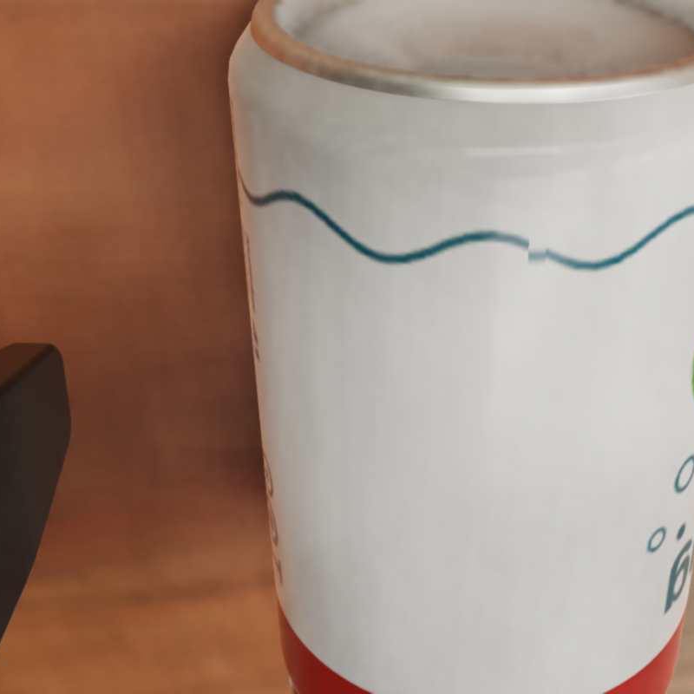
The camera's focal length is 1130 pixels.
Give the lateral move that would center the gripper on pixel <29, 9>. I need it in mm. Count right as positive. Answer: -55
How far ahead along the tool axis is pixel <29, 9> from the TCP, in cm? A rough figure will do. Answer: 4
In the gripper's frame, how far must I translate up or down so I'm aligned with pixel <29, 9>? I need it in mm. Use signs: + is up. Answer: 31
